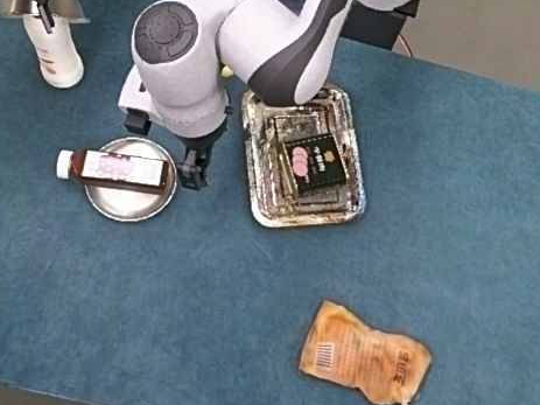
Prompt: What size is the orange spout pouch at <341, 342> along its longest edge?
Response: 7.3in.

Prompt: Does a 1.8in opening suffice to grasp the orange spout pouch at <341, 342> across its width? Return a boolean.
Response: False

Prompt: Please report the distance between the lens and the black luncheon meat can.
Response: 43.5in.

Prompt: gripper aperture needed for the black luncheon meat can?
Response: 4.2in.

